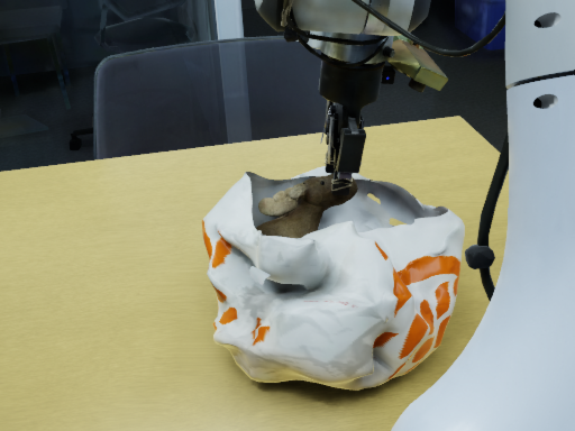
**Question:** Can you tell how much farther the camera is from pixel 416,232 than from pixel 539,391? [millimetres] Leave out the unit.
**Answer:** 651

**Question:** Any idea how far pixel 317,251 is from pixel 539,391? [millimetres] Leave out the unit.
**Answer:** 536

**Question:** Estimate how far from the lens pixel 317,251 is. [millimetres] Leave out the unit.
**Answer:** 864

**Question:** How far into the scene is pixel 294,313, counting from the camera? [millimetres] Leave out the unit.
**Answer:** 840

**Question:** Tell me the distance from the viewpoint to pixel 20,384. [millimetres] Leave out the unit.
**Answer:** 934

